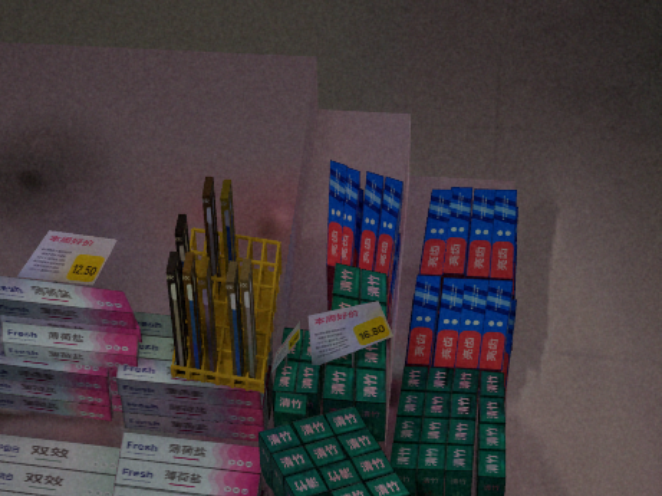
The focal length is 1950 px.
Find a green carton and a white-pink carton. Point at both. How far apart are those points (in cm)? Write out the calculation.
Green carton: at (286, 437), depth: about 298.5 cm
White-pink carton: at (185, 485), depth: about 303.5 cm
Offset in the image plane: about 17.5 cm
Depth offset = 303.5 - 298.5 = 5.0 cm
Straight-line distance = sqrt(offset in the image plane^2 + depth offset^2) = sqrt(17.5^2 + 5.0^2) = 18.2 cm
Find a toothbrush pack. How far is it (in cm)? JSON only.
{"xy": [196, 337], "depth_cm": 296.3}
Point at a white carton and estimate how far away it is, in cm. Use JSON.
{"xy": [52, 479], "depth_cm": 311.4}
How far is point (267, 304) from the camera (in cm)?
312.7
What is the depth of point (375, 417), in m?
3.054
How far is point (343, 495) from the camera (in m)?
2.907
